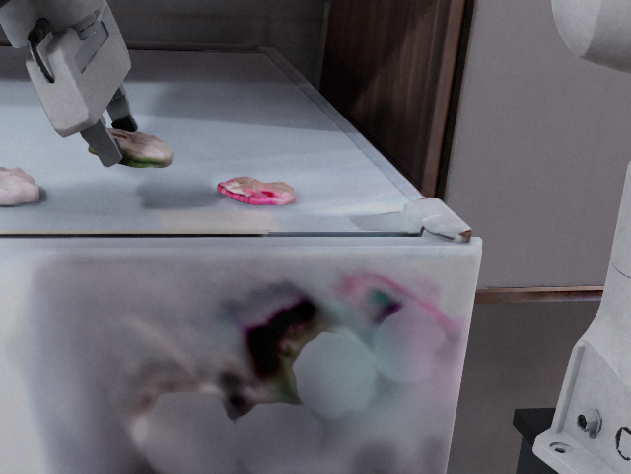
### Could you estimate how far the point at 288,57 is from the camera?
2.49 m

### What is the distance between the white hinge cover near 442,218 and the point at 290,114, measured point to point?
0.34 m

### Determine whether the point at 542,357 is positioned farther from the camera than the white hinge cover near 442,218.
yes

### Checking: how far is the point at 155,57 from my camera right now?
2.35 m

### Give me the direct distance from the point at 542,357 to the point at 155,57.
0.72 m

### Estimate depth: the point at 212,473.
1.89 m

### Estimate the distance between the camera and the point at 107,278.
1.79 m

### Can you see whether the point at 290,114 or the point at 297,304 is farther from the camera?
the point at 290,114

